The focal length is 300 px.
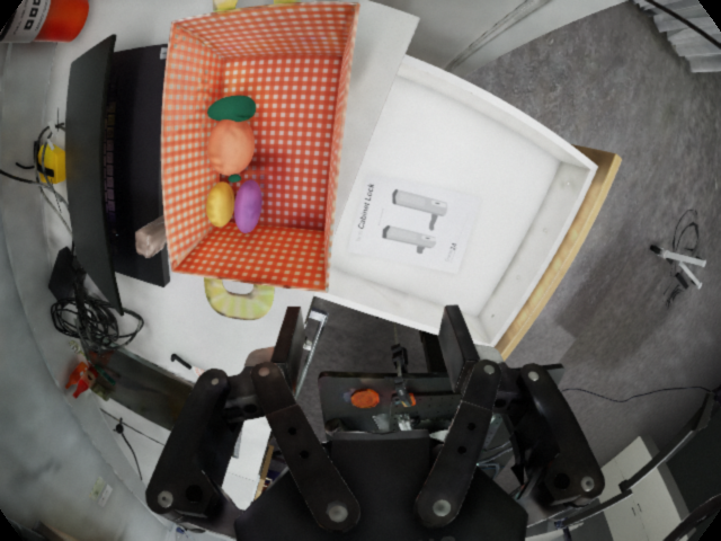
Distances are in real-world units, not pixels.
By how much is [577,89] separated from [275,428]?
155.6 centimetres

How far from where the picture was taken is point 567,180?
41.9cm

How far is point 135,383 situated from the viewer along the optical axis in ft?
1.790

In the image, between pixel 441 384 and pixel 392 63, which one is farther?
pixel 441 384

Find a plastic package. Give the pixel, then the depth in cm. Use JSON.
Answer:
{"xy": [156, 240], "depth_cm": 28.7}

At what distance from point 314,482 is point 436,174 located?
1.614 ft

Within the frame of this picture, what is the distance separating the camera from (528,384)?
0.304ft

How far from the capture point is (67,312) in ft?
1.568

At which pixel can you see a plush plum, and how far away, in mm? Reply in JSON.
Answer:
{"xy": [242, 211], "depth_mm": 301}

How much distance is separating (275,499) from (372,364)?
64.91 inches

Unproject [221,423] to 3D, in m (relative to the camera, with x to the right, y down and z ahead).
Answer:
(-0.050, 0.055, 0.089)

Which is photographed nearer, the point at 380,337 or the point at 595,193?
the point at 595,193

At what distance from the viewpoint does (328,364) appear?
1657mm

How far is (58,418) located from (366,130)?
1081 mm

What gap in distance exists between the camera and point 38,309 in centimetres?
38.8

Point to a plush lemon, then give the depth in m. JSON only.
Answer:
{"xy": [220, 216], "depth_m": 0.312}

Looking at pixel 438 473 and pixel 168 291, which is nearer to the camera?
pixel 438 473

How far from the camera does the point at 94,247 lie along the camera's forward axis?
0.970 feet

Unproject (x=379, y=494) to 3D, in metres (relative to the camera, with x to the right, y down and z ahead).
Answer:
(0.005, 0.061, 0.065)

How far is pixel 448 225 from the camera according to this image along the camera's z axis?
517 millimetres
